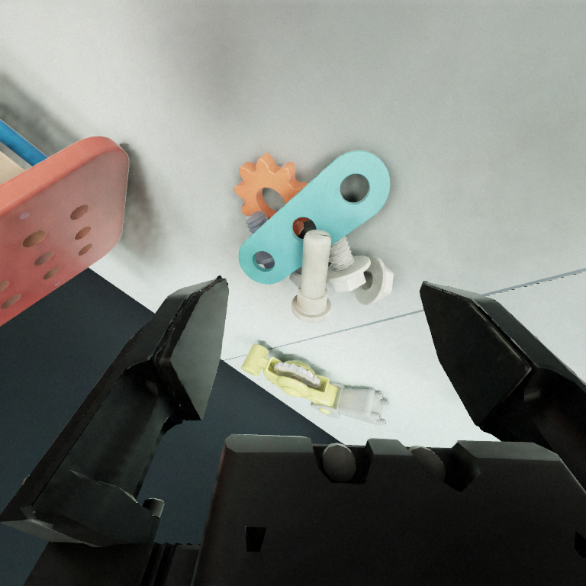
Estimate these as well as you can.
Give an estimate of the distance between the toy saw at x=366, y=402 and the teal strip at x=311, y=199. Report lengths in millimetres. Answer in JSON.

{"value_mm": 266}

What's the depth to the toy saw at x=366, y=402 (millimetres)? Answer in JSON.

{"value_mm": 306}

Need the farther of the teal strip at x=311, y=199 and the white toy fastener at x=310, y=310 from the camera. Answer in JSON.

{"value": "white toy fastener"}

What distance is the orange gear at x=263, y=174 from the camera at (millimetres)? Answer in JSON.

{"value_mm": 146}

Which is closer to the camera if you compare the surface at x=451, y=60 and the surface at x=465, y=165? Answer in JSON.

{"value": "surface at x=451, y=60"}

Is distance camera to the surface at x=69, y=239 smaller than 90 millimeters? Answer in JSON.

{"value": false}

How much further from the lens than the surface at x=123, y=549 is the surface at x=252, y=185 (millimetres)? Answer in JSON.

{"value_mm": 109}

